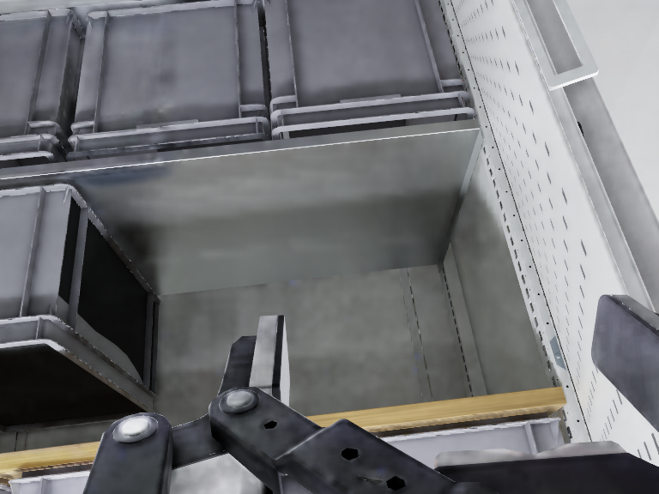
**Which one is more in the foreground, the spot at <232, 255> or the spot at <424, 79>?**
spot at <424, 79>

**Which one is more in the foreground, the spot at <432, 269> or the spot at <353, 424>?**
spot at <353, 424>

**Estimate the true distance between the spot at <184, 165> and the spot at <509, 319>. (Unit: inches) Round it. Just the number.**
28

